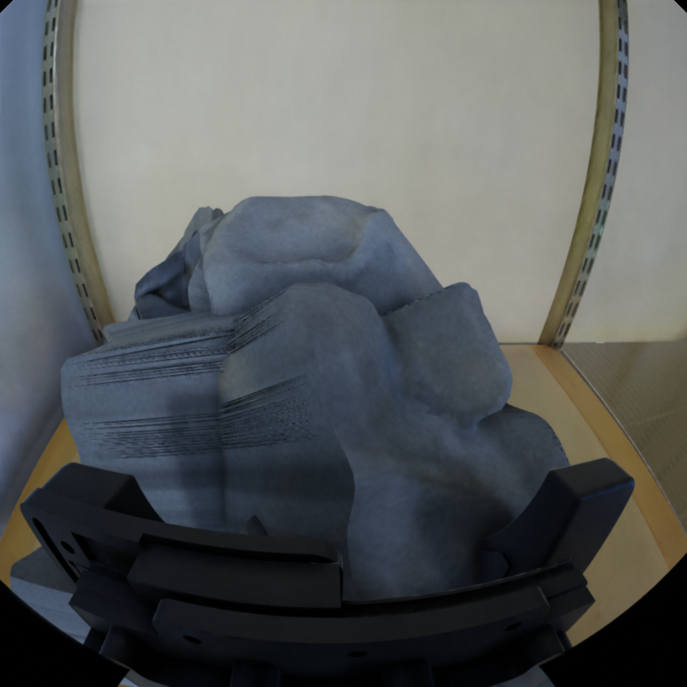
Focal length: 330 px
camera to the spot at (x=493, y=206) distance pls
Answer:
313 millimetres
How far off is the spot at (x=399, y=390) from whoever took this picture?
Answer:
104 millimetres
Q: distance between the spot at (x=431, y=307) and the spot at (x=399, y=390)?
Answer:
33 millimetres
